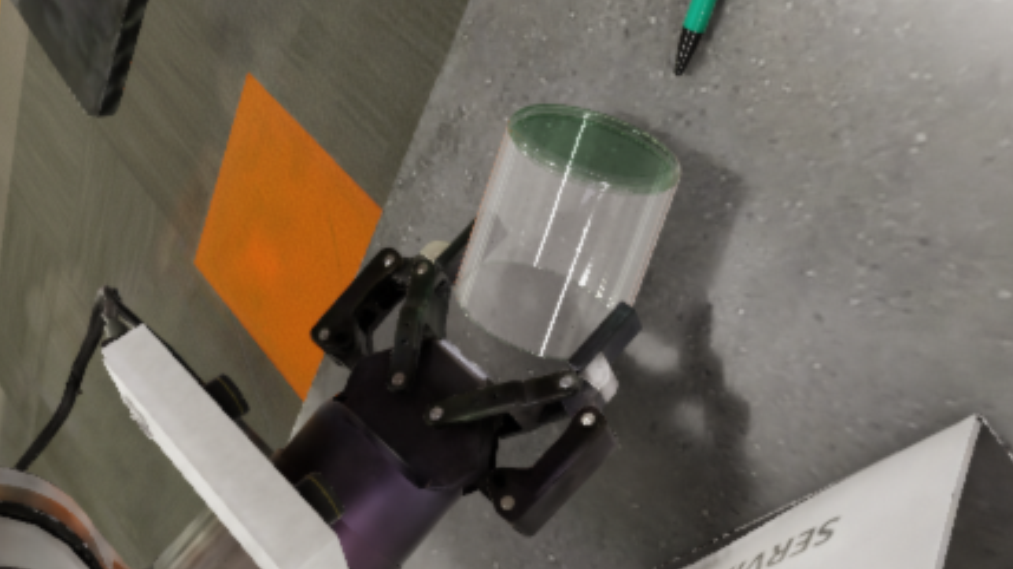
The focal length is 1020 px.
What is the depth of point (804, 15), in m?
0.412
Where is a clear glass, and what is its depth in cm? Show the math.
Pixel: (530, 279)
Opposite edges: (523, 354), (603, 113)
Span in the image = √((603 − 523)² + (354 − 113)²) = 254 px
Actual span ≈ 11.4 cm
Depth = focal length × actual span ÷ span in the image = 1020 × 11.4 ÷ 254 = 45.8 cm
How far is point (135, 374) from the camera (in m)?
0.401
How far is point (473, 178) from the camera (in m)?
0.564
